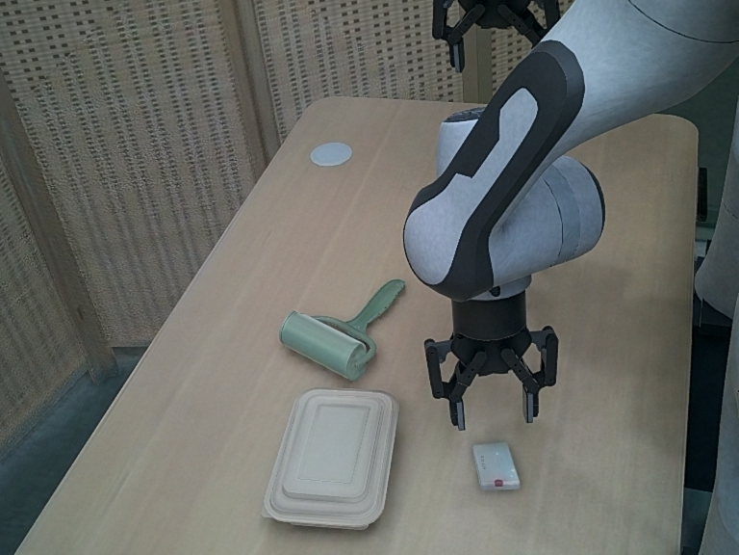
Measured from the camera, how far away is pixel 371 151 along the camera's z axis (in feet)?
5.147

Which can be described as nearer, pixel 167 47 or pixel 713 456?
pixel 713 456

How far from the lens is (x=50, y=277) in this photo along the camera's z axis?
6.734ft

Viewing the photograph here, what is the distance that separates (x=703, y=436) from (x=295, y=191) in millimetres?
721

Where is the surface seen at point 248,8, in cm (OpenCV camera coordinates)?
(-22.8, -50.7, 174.6)

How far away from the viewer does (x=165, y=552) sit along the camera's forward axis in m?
1.008

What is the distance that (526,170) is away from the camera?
0.661 m

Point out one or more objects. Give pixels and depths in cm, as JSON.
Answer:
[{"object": "green lint roller", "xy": [297, 336], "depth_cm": 118.2}]

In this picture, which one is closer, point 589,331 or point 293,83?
point 589,331

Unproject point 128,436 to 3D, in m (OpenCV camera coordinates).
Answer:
(-0.297, 0.195, 1.141)

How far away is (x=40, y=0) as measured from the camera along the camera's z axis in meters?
1.688

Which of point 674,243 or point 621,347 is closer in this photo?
point 621,347

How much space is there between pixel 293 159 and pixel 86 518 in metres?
0.732

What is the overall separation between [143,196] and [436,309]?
94.9cm

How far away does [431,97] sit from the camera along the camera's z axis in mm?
1982

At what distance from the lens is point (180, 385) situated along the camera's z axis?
3.927ft

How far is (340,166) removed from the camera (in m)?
1.545

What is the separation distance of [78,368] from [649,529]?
1.587m
